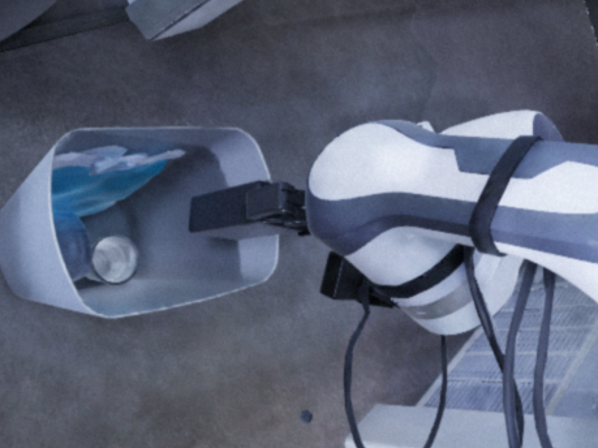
Along the viewing direction, how far away is the cup at pixel 119,249? Measure in centimetres. Digits only.
94.5
Who's farther from the camera here, the blue package at pixel 94,177 or the surface at 563,300?
surface at 563,300
Need depth of the surface at 237,14 from the camera. Measure in centimetres. Digits only.
121.8
Now determine: the surface at 119,354 or the surface at 456,93, which is farther from the camera?
surface at 456,93
How far is the blue package at pixel 94,177 located from the cup at pixel 119,249? Measure in centimetres. Digits only.
16.8
The surface at 214,276 is how far from the camera? Measure in centimetres. Digits only.
85.4
For the surface at 484,102 and the surface at 141,383, whose distance to the camera is larger?
surface at 484,102
Roughly how far is the surface at 141,383 from the surface at 119,354 in the actual scene? Measure in centimetres. Digits only.
5.8
